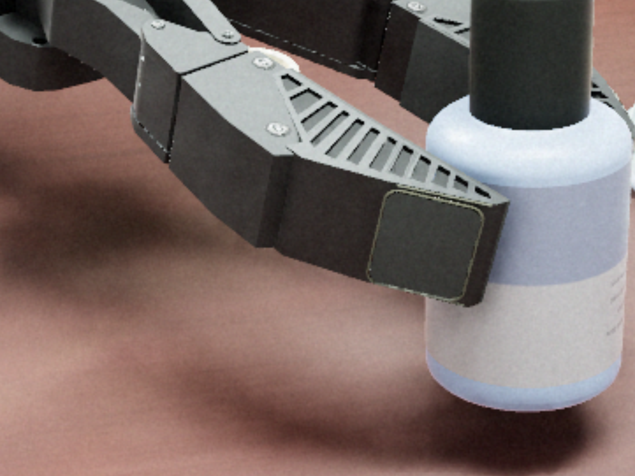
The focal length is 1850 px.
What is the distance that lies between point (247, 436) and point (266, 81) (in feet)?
0.289

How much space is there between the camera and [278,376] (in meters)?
0.464

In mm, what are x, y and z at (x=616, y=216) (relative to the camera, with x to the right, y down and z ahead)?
(64, -5, 399)

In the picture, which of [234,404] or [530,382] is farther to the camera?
[234,404]

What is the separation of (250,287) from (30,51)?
0.303 feet

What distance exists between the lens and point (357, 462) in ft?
1.409

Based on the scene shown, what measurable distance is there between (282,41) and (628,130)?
108 millimetres

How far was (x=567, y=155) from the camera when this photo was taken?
0.387 meters

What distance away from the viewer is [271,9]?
0.471 m

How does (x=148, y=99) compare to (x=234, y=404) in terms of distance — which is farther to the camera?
(x=234, y=404)

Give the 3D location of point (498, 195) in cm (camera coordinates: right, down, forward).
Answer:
(3.8, -0.9, 38.6)

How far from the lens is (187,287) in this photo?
507 mm

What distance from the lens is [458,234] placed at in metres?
0.387

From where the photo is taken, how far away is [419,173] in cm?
39.1

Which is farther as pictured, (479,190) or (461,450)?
(461,450)

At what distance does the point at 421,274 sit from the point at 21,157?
22.8 centimetres

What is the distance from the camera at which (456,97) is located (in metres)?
0.448
